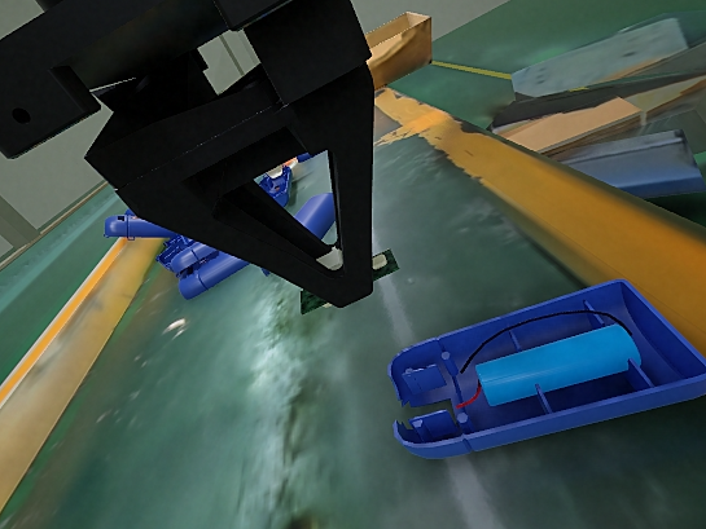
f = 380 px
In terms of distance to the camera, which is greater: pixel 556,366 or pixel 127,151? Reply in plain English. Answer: As for pixel 556,366 and pixel 127,151, the farther away is pixel 556,366.
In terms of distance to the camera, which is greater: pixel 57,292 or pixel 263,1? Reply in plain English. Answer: As for pixel 57,292 and pixel 263,1, the farther away is pixel 57,292.
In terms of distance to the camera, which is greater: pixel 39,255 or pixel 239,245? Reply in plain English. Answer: As for pixel 39,255 and pixel 239,245, the farther away is pixel 39,255.
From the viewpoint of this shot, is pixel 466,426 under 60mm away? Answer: no
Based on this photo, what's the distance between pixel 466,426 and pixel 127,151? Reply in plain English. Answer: The real-world distance between pixel 466,426 and pixel 127,151 is approximately 123mm.
